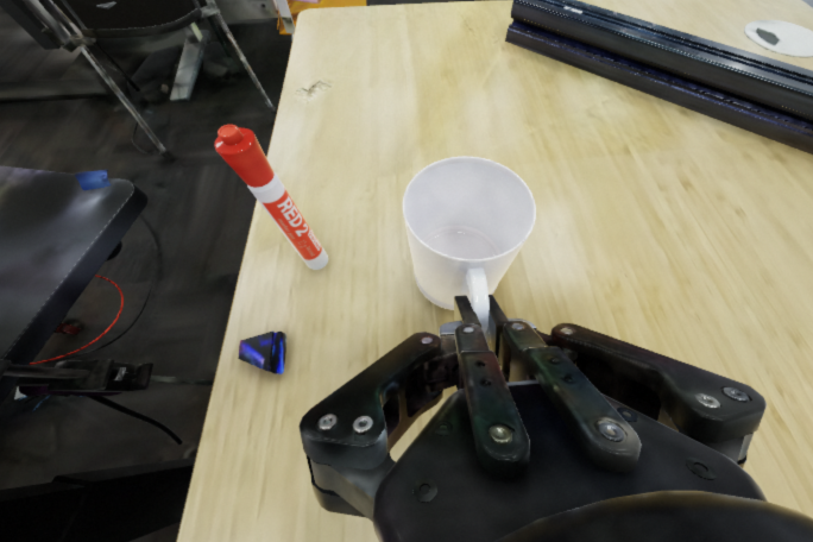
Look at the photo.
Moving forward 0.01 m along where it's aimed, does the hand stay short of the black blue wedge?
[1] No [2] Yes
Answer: 2
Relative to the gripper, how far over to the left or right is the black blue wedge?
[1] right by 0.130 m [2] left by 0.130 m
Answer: 2
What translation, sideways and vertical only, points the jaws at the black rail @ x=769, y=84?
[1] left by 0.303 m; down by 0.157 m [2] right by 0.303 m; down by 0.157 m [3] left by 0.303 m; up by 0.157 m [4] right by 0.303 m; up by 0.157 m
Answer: 4
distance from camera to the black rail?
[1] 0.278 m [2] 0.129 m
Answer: 1
